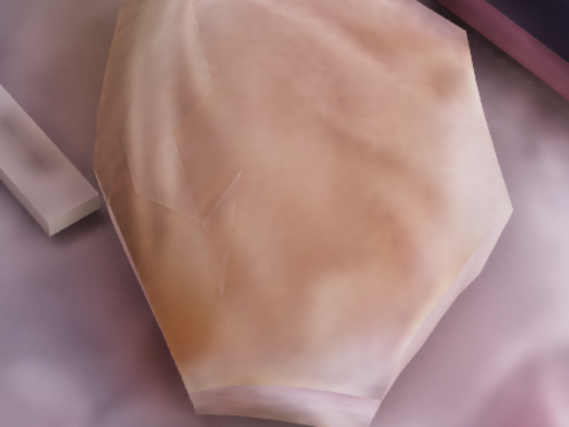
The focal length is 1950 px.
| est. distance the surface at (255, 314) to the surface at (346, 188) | 2.6 centimetres |
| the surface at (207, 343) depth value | 31.9 centimetres |
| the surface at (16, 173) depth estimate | 35.3 centimetres |
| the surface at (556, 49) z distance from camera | 36.5 centimetres |
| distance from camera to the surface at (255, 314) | 31.9 centimetres |
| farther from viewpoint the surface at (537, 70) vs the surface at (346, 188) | The surface at (537, 70) |
